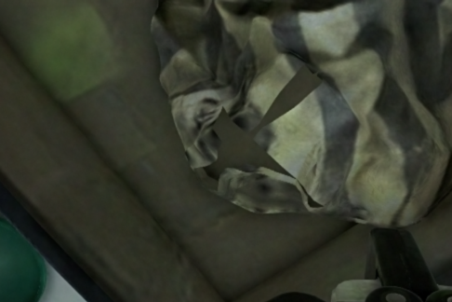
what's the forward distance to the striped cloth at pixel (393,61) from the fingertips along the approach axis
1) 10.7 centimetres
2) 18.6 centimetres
2)

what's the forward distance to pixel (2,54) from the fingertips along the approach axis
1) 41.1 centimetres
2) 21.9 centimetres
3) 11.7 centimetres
2)

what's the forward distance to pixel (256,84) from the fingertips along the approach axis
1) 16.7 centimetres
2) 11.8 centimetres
1)

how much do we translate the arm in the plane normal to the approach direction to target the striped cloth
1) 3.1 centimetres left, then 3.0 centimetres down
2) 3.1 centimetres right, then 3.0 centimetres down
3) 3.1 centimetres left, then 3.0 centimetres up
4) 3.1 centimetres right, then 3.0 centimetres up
4)

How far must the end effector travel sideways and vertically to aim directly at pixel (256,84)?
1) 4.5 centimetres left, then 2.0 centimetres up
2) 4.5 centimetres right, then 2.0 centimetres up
1)

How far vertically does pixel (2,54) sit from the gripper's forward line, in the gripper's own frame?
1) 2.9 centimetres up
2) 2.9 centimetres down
1)

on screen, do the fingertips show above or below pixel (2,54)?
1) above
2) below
2)

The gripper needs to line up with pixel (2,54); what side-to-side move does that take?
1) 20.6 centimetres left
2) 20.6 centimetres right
1)

